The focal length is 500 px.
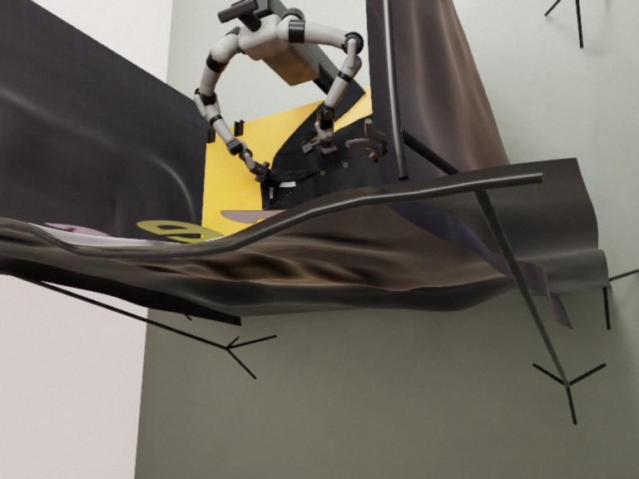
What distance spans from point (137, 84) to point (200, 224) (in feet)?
3.243

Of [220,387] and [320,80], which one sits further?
[220,387]

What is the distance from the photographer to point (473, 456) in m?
2.425

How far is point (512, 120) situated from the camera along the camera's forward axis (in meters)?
2.711

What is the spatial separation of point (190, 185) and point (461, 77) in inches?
85.37

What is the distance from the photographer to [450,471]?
2.459 metres

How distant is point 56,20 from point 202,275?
74.13 inches

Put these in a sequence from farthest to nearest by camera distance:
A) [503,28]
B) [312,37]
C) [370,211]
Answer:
1. [503,28]
2. [312,37]
3. [370,211]

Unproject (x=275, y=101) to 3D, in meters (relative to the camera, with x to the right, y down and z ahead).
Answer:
(-0.312, -0.991, 3.559)

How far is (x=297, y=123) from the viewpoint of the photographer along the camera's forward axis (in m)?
2.467

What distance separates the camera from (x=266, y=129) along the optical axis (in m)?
2.554

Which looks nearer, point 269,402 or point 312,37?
point 312,37

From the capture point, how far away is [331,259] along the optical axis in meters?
1.443

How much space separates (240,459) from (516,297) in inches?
74.38

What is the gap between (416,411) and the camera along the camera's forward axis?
8.540ft

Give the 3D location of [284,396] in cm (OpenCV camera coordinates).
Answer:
(-21.3, 94.3, 299.2)

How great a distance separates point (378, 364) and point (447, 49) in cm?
186.6

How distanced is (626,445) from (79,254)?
7.558 feet

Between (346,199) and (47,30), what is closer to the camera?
(346,199)

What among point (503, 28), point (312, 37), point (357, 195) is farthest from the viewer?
point (503, 28)

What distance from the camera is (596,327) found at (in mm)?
2301

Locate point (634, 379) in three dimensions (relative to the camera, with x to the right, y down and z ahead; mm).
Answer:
(1385, 616, 2189)

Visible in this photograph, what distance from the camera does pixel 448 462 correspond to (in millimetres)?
2474
